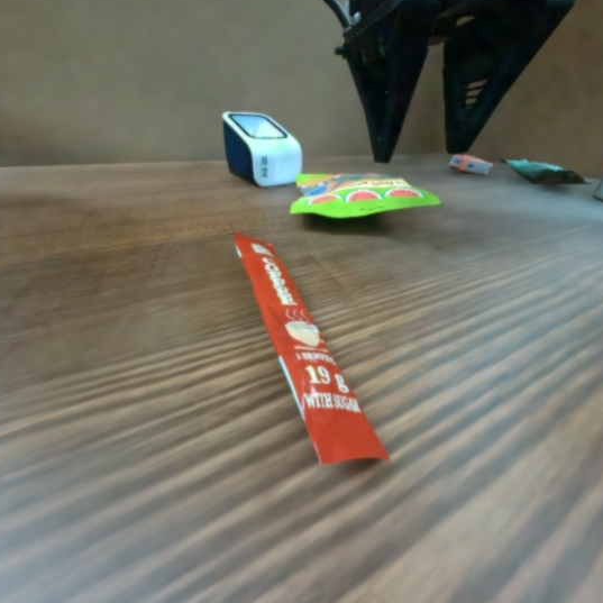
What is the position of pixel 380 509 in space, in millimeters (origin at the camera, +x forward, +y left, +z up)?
(87, -21, -60)

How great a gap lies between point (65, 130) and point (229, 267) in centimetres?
47.4

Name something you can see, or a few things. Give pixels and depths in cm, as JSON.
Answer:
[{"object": "red coffee stick", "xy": [320, 389], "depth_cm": 9.5}, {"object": "wet wipes packet", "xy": [528, 173], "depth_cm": 51.1}, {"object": "white electronic gadget", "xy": [246, 134], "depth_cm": 32.7}, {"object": "colourful candy bag", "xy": [367, 192], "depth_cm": 25.1}]

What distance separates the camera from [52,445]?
82 millimetres

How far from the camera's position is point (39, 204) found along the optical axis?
9.21 inches

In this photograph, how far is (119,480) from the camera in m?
0.079

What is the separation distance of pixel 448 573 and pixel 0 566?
11.5 cm

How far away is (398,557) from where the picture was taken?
7.9 cm

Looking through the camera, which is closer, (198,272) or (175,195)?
(198,272)

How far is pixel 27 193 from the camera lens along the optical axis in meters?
0.256

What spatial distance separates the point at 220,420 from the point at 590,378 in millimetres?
170

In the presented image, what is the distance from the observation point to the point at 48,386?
9.6cm

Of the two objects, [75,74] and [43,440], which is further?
[75,74]

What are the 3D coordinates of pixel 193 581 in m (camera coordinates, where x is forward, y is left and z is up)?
(0.068, 0.029, -0.068)

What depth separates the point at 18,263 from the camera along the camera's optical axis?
0.153 meters

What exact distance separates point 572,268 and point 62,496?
344 millimetres

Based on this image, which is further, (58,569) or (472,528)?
(472,528)

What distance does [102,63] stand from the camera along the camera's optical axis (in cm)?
32.9
